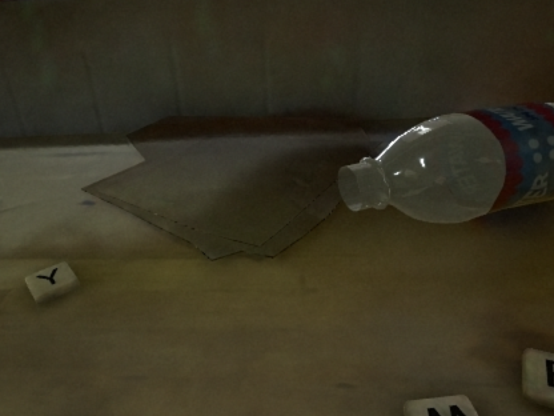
From the lens, the spot at (99,232) is about 0.24 m away.
The vector from the flat sheet at (196,174) to the spot at (109,162) has a length of 0.08 m.
Between the spot at (454,283) and the clear bottle at (418,164), the distance is 0.05 m.
From the spot at (414,308) to the spot at (99,232) it is 0.16 m.
Seen from the camera, the flat sheet at (196,174) lies at a depth of 0.29 m.
Between the spot at (109,162) and the clear bottle at (418,164), the one more in the foreground is the clear bottle at (418,164).
